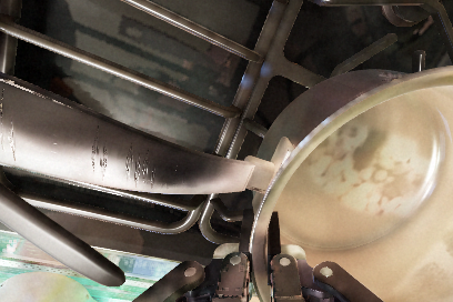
If the end effector should aim straight at the stove grate at (x=434, y=8), what in-plane move is needed? Use millimetres.
Answer: right by 152mm, up by 124mm
Along the approach direction, how far must the gripper still advance to reach the stove grate at (x=434, y=8)? Use millimetres.
Answer: 148mm
